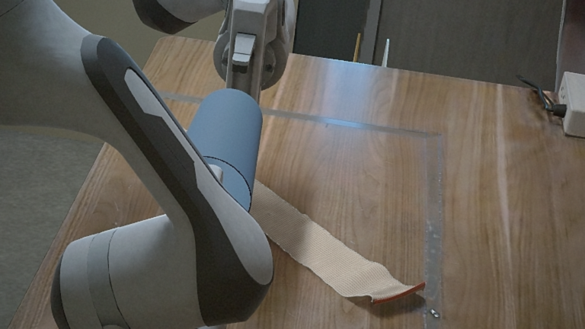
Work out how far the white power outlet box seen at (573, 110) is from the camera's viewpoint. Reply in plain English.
The camera is 1.92 m from the white power outlet box seen at (573, 110).
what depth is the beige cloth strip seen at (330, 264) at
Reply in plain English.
Somewhere near 1.57 m.
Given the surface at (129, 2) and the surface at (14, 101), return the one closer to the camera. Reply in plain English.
Should be the surface at (14, 101).
